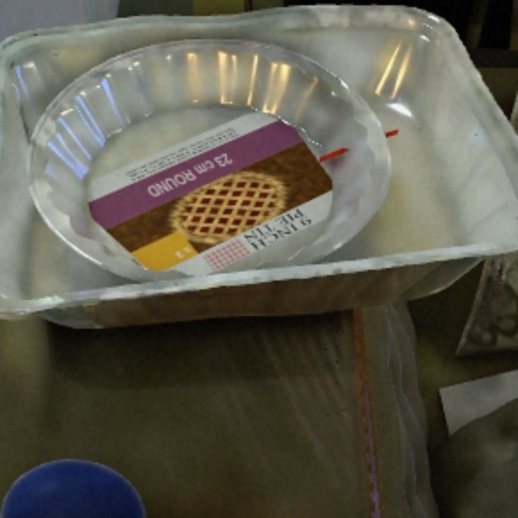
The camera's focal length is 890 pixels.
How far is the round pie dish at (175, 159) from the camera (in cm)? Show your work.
Physical size ≈ 23.2 cm
Edges: (26, 176), (389, 137)
Apparent size = sqrt((389 - 26)^2 + (176 - 137)^2) = 365 px
Distance from the camera = focal length * physical size / apparent size = 890 * 23.2 / 365 = 56.6 cm
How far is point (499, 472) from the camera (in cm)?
110.0
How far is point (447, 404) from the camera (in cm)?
123.2
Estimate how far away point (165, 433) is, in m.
0.484
